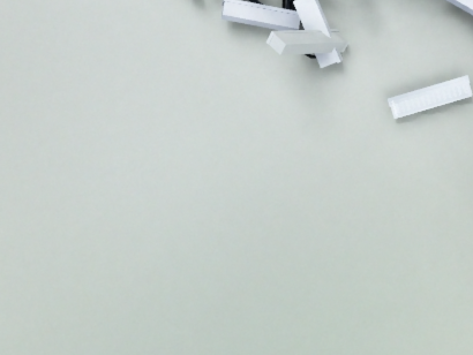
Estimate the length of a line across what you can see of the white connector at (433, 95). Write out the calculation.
Real span ≈ 3.0 cm
Edge pixels: (391, 108), (469, 85)
Apparent span = √((469 − 391)² + (108 − 85)²) = 81 px
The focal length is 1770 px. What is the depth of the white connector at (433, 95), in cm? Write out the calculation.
Distance = focal length × real span ÷ apparent span = 1770 × 3.0 ÷ 81 = 65.6 cm
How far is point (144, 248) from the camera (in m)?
0.657
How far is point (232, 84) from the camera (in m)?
0.663
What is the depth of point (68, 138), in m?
0.662
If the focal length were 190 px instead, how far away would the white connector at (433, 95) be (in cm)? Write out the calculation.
Distance = focal length × real span ÷ apparent span = 190 × 3.0 ÷ 81 = 7.0 cm
